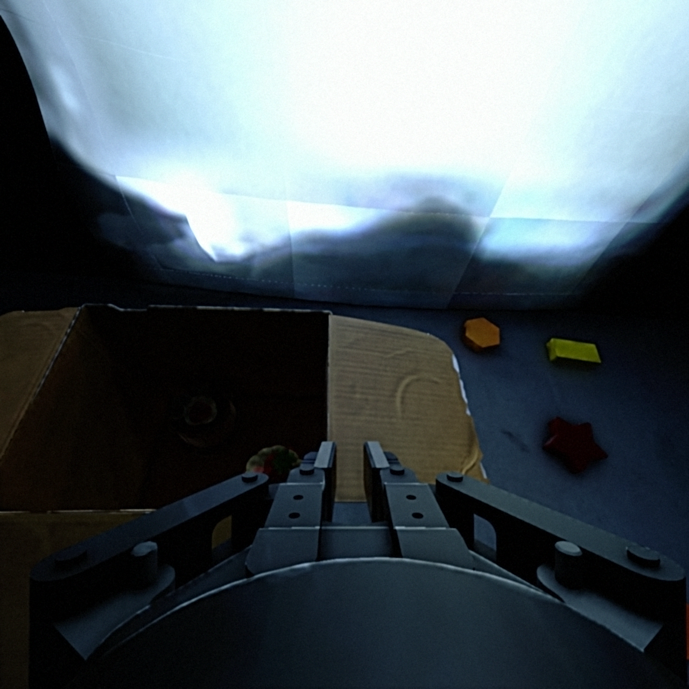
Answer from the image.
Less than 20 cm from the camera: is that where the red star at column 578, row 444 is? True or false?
False
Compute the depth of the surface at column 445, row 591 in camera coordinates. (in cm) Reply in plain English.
Estimated at 2.4 cm.
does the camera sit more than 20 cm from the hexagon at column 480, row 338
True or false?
True
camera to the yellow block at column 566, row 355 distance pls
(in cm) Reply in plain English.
Depth: 43.6 cm.
